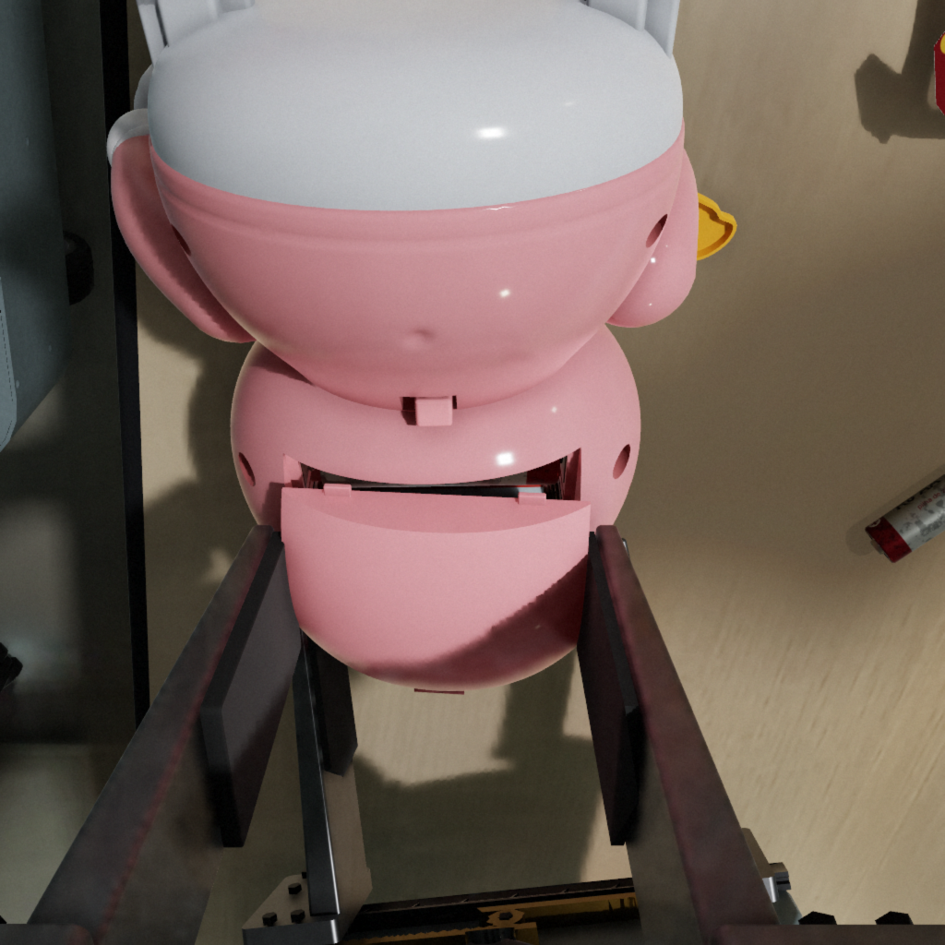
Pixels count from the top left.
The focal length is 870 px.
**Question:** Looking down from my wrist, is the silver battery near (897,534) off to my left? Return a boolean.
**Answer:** false

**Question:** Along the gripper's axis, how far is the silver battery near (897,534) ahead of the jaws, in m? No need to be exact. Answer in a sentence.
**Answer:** The gripper's remaining advance to be level with the silver battery near (897,534) is 0.09 metres.

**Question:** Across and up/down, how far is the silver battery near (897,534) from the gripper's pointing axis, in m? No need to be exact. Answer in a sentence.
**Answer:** The alignment correction needed for the silver battery near (897,534) in the gripper's frame is 0.14 metres to the right and 0.04 metres down.

